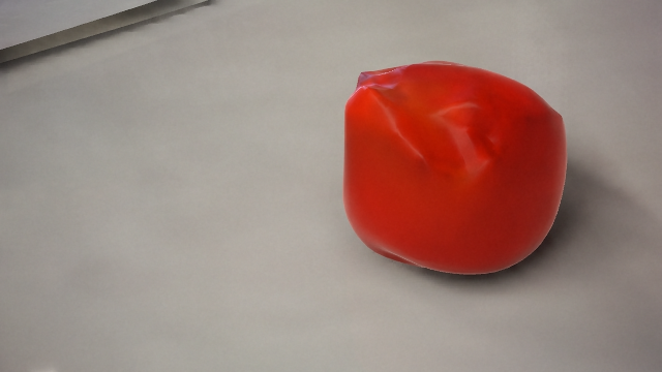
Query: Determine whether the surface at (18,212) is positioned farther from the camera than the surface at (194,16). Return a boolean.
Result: false
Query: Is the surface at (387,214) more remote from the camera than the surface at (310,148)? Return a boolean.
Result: false
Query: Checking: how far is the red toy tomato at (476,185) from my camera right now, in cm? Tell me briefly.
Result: Approximately 41.2 cm.
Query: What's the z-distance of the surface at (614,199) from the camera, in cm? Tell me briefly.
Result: The camera is 46.0 cm from the surface at (614,199).
